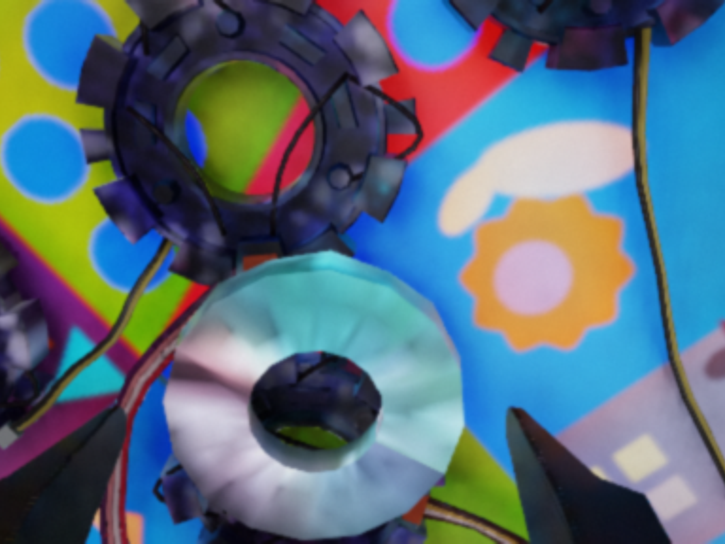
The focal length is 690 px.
The picture puts the silvery-white ring at (225, 342) at a depth of 5 in.
The picture puts the surface at (38, 374) at a depth of 6 in.
The picture puts the surface at (55, 495) at a depth of 4 in.
A string stretched from the surface at (380, 206) to the surface at (55, 495) would measure 3 in.
